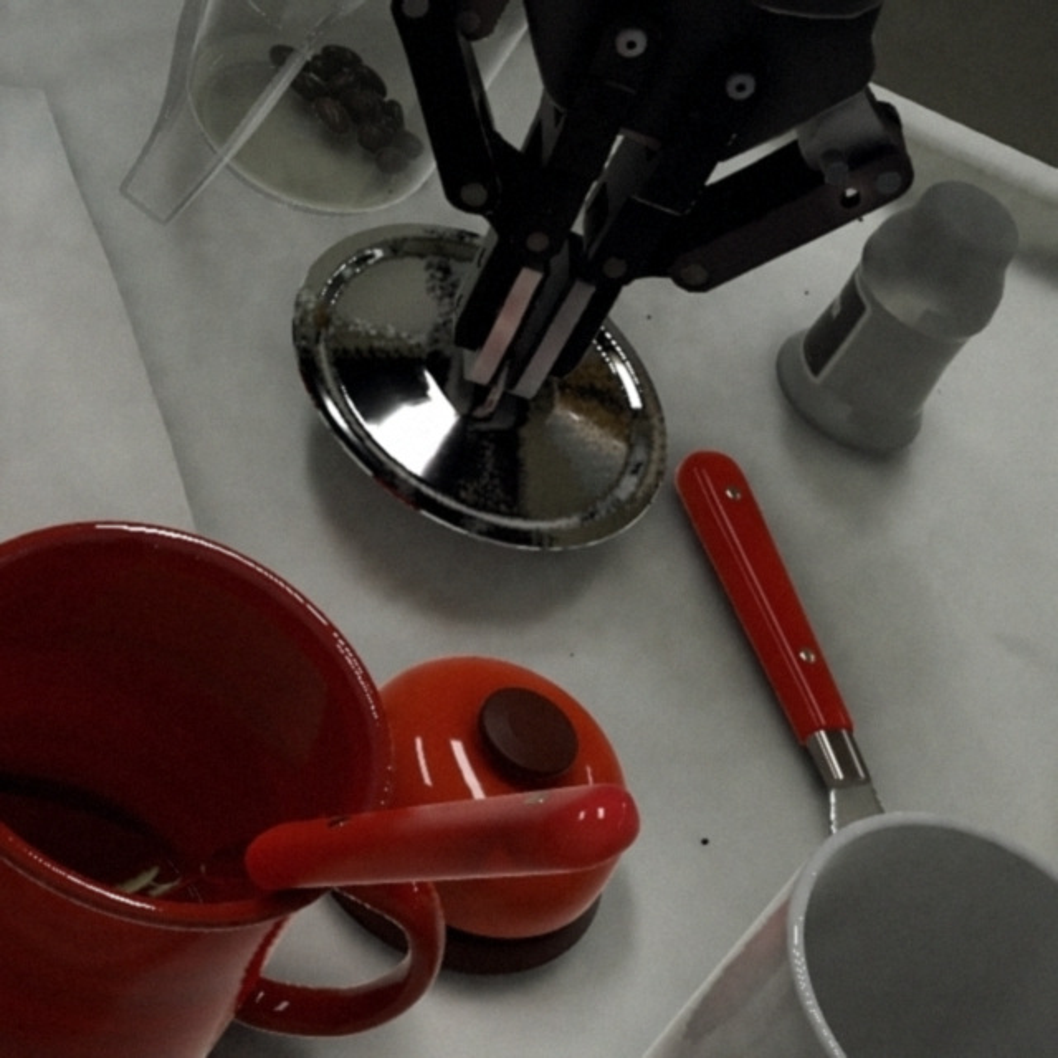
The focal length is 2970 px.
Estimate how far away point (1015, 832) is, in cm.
72.4
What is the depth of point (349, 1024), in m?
0.58
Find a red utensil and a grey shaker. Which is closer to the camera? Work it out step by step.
Red utensil: pixel (543, 835), depth ≈ 46.1 cm
Grey shaker: pixel (875, 339), depth ≈ 77.2 cm
Depths: 46.1 < 77.2
Closer to the camera: red utensil
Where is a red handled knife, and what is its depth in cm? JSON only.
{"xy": [782, 612], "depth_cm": 72.4}
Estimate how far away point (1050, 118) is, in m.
2.36
